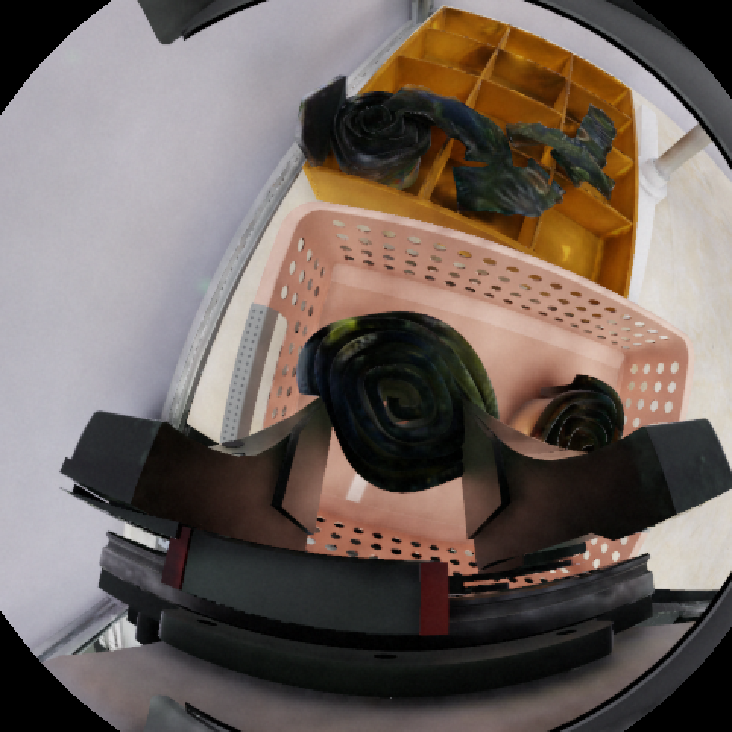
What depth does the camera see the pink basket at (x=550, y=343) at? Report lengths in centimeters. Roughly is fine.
Looks like 22 centimeters.
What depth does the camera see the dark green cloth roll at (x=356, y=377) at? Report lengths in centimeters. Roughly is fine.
Looks like 13 centimeters.
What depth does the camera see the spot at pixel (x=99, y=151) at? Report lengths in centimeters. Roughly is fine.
Looks like 10 centimeters.
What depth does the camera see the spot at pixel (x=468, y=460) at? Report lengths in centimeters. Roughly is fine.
Looks like 12 centimeters.
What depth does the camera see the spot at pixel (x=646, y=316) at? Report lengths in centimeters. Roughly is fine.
Looks like 13 centimeters.
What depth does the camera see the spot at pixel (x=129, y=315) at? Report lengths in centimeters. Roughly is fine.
Looks like 20 centimeters.
